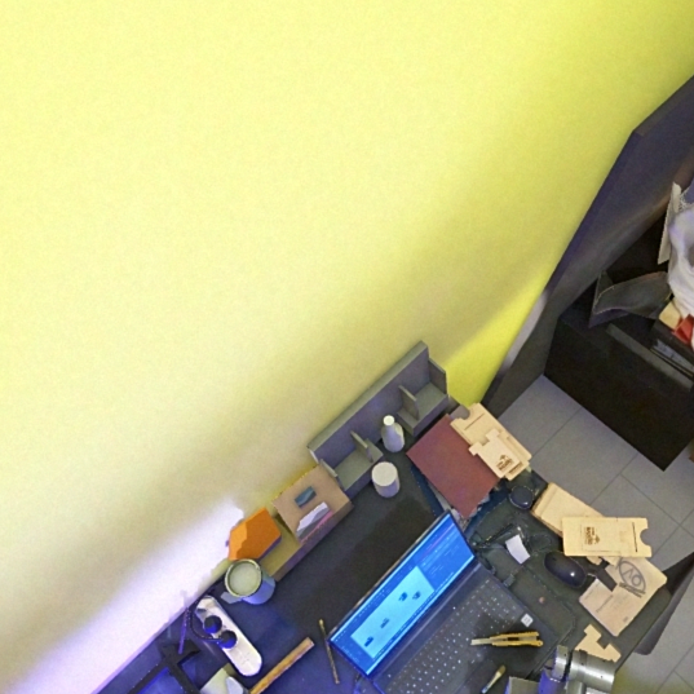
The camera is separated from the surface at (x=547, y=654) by 4.8 ft.
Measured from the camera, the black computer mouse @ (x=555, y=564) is 5.1 ft away.
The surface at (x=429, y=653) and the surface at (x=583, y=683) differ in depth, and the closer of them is the surface at (x=583, y=683).
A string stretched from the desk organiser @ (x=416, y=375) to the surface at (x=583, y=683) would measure 2.5 ft.
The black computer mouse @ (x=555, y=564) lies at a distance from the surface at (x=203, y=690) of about 2.8 ft.
